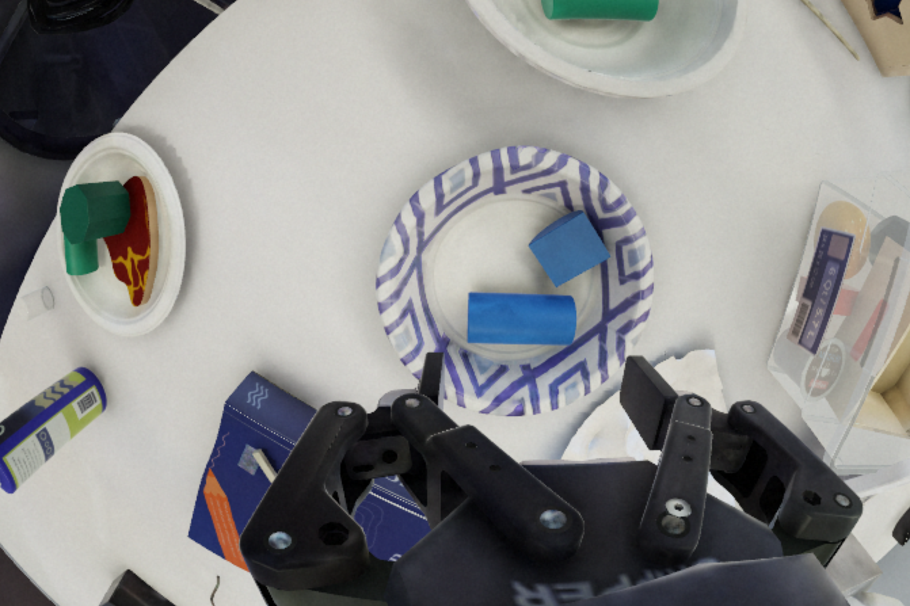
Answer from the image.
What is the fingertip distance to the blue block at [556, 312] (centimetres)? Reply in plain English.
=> Looks like 6 centimeters.
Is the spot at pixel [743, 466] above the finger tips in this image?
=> No.
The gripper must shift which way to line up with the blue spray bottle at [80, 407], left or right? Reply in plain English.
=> Left for the blue spray bottle at [80, 407].
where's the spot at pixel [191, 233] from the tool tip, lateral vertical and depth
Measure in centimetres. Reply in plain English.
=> Estimate: 21 centimeters left, 5 centimeters up and 9 centimeters forward.
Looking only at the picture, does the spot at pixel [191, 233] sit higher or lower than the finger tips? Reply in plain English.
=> The spot at pixel [191, 233] is higher in the picture.
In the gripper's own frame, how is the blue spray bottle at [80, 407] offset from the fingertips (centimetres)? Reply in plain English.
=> In the gripper's own frame, the offset from the fingertips to the blue spray bottle at [80, 407] is 36 centimeters left, 8 centimeters down and 5 centimeters forward.
